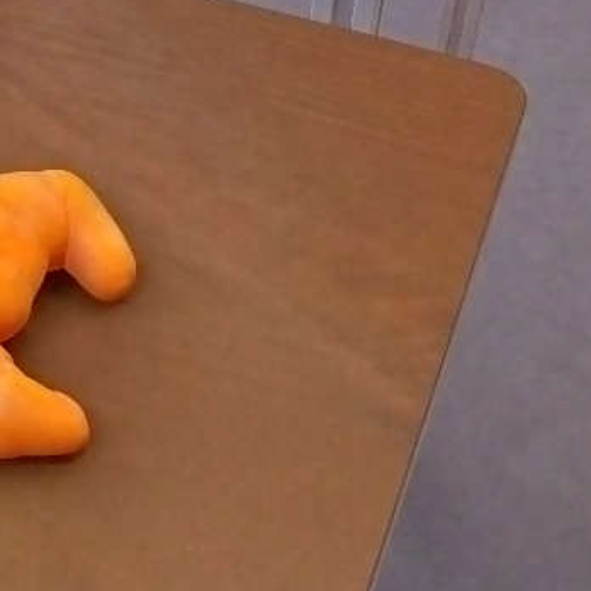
Prompt: Relative to the camera, is the spot at x=552, y=61 farther off than the spot at x=43, y=24? Return a boolean.
Response: true

Prompt: How far is the spot at x=517, y=65 from where the picture was taken? I need it in cm.
Response: I'd say 163.8 cm.

Prompt: What depth would a depth sensor at the camera report for the spot at x=435, y=274? I need it in cm.
Response: Around 40.5 cm.

Prompt: Where along the depth axis is the spot at x=228, y=303, counting from the camera? I need it in cm.
Response: It's 39.2 cm away.

Prompt: Between the spot at x=308, y=408 and the spot at x=561, y=209, which is nearer the lens?
Response: It's the spot at x=308, y=408.

